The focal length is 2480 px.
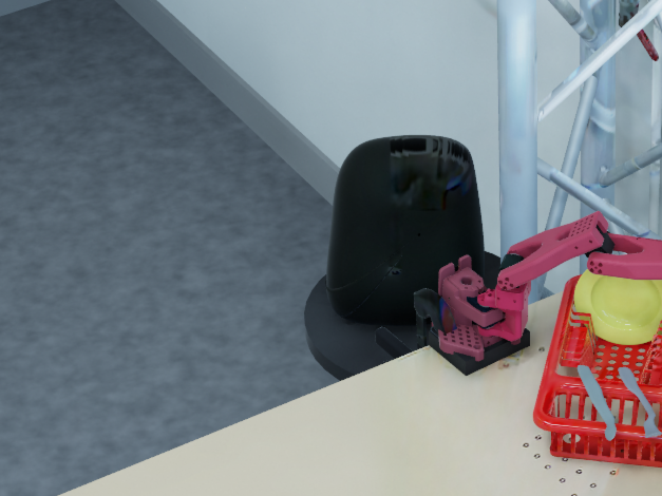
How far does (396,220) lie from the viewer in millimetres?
3350

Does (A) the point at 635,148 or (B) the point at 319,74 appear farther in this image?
(B) the point at 319,74

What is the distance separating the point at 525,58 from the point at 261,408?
123.5cm

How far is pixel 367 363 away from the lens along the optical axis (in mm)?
3452

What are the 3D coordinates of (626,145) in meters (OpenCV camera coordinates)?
(0.437, -0.152, 3.662)

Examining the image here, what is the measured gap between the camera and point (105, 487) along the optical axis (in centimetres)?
293.0

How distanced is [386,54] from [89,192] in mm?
770

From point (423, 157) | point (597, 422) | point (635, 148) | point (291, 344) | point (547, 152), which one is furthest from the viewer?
point (291, 344)

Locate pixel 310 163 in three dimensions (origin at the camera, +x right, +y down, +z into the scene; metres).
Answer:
(-0.038, -0.161, 4.696)

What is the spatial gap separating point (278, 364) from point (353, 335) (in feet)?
2.623

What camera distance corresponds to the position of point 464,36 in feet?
13.125

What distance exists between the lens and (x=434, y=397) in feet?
9.957

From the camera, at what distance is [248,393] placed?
4.233 metres

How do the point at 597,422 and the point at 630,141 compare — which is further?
the point at 630,141

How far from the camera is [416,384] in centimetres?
305.6

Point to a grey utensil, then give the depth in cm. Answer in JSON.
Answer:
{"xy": [588, 384], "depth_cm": 292.9}

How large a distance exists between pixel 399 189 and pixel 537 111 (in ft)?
0.779

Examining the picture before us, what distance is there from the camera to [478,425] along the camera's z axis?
2.987 m
